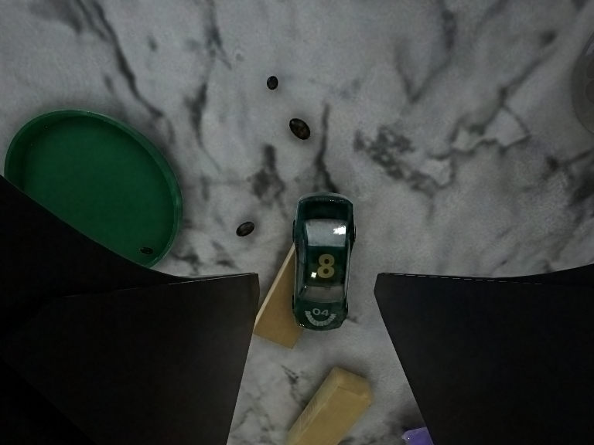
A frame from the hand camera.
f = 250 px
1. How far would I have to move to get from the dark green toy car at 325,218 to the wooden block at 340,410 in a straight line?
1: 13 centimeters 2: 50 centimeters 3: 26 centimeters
1
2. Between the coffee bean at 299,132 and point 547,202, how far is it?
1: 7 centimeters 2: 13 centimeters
2
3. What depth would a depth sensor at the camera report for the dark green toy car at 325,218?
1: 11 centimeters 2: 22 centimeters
1
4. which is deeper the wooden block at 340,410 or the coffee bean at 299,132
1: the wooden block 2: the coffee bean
1
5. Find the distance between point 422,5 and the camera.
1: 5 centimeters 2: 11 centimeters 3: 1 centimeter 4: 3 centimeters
2
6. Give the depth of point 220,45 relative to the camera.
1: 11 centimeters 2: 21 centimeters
1
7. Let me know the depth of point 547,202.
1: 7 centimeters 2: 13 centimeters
2
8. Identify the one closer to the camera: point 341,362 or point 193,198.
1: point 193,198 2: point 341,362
1
